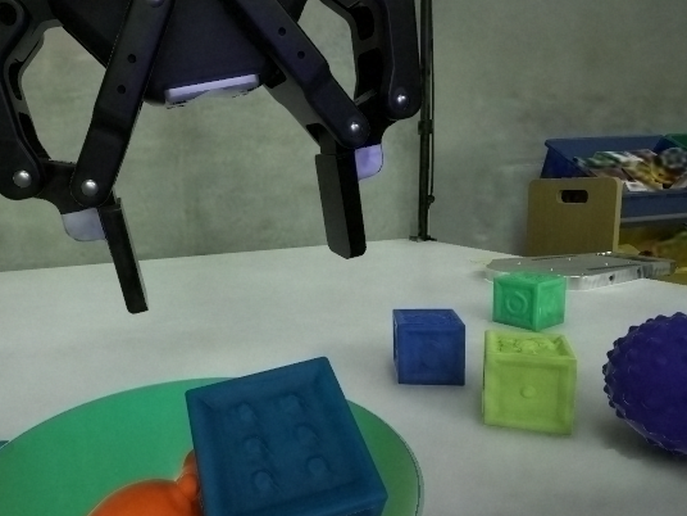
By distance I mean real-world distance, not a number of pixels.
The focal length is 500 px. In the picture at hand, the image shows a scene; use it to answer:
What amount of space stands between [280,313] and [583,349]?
34.7 centimetres

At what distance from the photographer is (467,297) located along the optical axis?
757 millimetres

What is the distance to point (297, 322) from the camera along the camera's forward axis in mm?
629

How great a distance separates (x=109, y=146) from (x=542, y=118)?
177.7 cm

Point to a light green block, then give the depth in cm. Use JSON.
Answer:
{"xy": [517, 372], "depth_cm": 36.2}

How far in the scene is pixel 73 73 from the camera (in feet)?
3.598

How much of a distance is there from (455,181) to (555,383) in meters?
1.340

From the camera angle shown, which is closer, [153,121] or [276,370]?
[276,370]

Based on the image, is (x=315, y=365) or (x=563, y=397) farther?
(x=563, y=397)

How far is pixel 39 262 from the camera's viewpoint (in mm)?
1115

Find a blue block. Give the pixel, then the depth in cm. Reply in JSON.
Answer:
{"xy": [289, 451], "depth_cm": 15.7}

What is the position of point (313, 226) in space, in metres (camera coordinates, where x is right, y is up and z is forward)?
(-0.097, 0.084, 1.372)

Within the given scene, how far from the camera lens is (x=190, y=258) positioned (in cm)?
121.2

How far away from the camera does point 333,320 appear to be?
640 mm

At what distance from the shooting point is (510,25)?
64.75 inches

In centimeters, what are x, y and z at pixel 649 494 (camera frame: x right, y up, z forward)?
(15.9, -12.8, 29.9)

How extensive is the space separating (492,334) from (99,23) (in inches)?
13.63

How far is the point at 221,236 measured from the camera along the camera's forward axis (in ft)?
4.198

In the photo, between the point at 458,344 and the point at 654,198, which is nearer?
the point at 458,344
